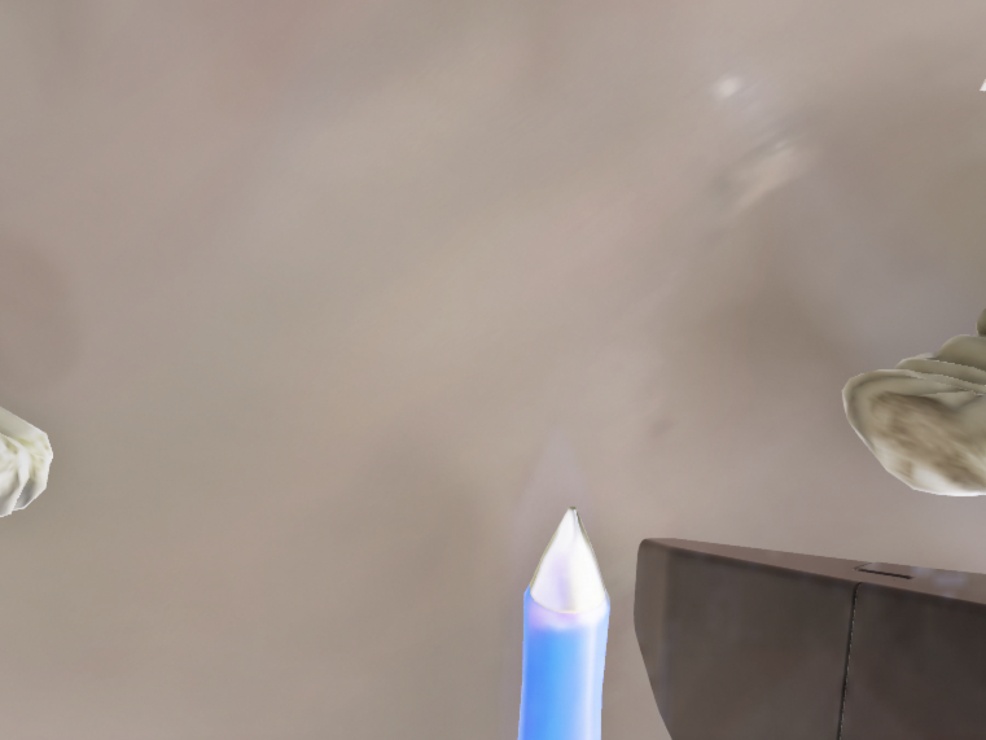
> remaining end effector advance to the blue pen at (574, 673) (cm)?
6.6 centimetres
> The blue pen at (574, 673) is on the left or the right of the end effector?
right
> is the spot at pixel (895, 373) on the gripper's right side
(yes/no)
yes
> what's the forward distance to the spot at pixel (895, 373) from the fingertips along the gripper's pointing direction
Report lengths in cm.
4.7 centimetres
